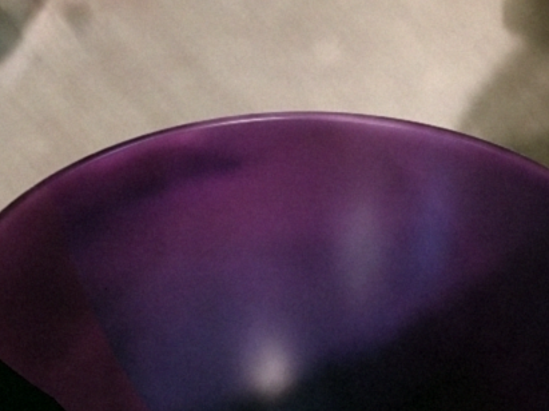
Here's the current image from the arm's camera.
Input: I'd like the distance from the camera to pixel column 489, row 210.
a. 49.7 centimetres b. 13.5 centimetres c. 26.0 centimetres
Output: b
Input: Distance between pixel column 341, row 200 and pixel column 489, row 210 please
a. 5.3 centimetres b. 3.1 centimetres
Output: b
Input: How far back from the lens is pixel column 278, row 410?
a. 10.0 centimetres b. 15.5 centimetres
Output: b
